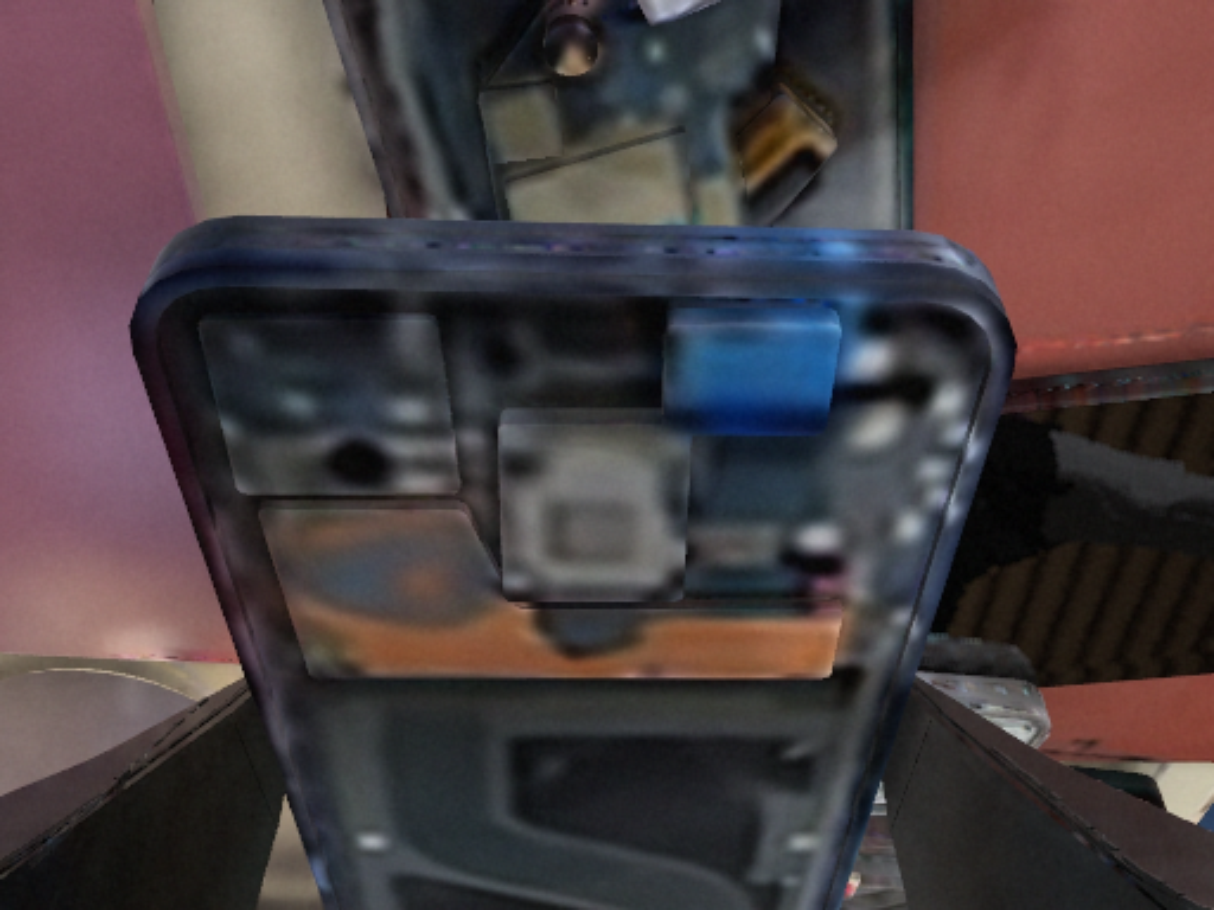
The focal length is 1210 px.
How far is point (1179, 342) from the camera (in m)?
0.213
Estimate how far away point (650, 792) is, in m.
0.152
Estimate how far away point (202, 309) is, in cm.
9.8
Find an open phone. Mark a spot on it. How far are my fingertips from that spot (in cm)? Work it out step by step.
Where the fingertips would meet: at (581, 660), depth ≈ 14.5 cm
Open phone: at (771, 468), depth ≈ 11.1 cm
Forward = object depth - fingertip depth = 11.1 - 14.5 = -3.4 cm
Right of the fingertips ≈ 1.8 cm
Down from the fingertips ≈ -2.3 cm
Total distance = sqrt(forward^2 + right^2 + down^2) = sqrt((-3.4)^2 + 1.8^2 + (-2.3)^2) = 4.5 cm
